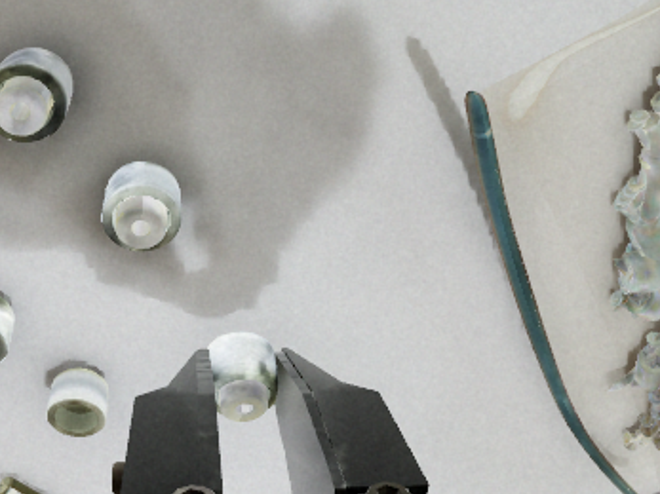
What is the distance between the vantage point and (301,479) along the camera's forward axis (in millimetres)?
98

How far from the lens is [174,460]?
3.08 inches

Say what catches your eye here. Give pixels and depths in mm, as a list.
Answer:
- short silvery cylinder (158, 175): 120 mm

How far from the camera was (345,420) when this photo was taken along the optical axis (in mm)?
92

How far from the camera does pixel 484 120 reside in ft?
0.357

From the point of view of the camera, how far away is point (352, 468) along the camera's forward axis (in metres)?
0.080

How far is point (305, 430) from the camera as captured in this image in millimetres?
96

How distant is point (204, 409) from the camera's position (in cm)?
9.1
